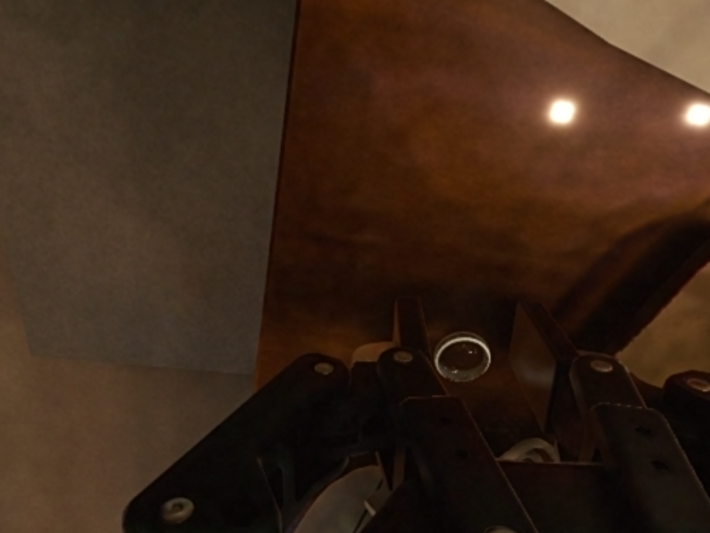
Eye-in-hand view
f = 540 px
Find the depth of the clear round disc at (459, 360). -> 17.4 cm
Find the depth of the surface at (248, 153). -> 94.4 cm
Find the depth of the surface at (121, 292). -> 106.4 cm
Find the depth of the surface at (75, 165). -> 95.2 cm
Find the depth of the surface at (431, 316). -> 17.6 cm
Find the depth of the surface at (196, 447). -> 9.3 cm
